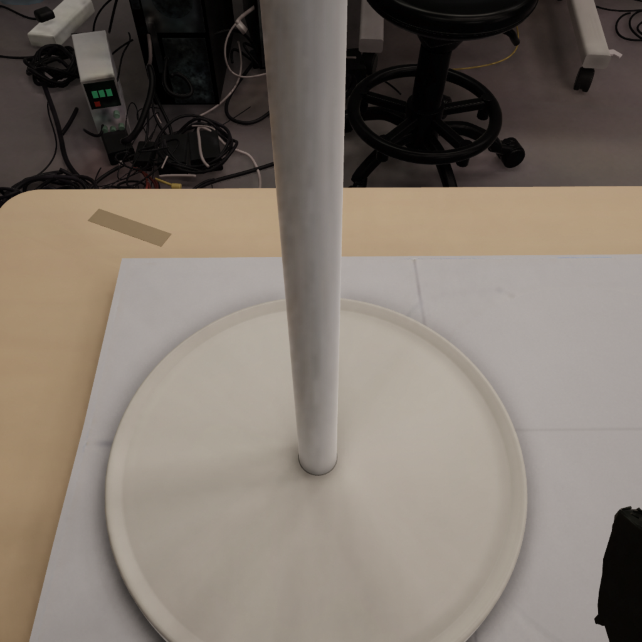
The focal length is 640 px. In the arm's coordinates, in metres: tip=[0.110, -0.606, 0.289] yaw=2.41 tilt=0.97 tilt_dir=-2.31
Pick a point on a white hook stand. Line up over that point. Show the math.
White hook stand: pixel (364, 456)
Going straight down, the gripper lands: below the picture
Error right in the picture ≈ 0.029 m
Error up in the picture ≈ 0.116 m
Picture right, in the arm's axes = (cos(yaw), sin(yaw)) = (cos(2.41), sin(2.41)) = (-0.744, 0.668)
Picture up, in the arm's axes = (-sin(yaw), cos(yaw)) = (-0.668, -0.744)
Move = error right × picture right + error up × picture up = 0.029 × (-0.744, 0.668) + 0.116 × (-0.668, -0.744) = (-0.099, -0.067) m
New position = tip + move = (0.110, -0.606) + (-0.099, -0.067) = (0.011, -0.673) m
Length of the move = √((-0.099)² + (-0.067)²) = 0.120 m
Lined up before moving (within 0.02 m)? 0.120 ≥ 0.02, so no
